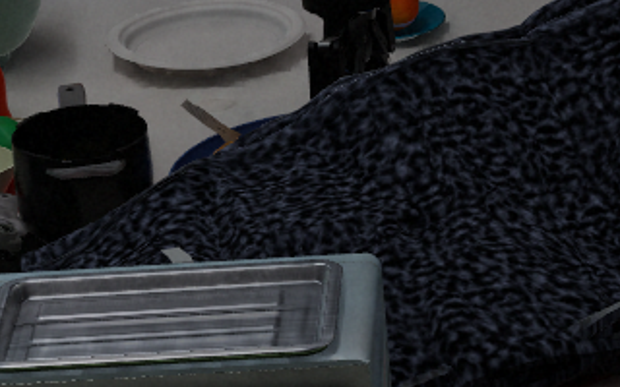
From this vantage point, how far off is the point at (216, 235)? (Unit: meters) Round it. 3.2
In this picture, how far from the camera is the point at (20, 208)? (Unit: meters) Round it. 3.5
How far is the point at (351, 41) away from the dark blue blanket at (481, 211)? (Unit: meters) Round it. 0.4
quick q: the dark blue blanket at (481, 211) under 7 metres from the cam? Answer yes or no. yes
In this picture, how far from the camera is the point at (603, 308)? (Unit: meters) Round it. 3.1
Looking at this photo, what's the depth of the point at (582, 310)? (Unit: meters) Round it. 3.0
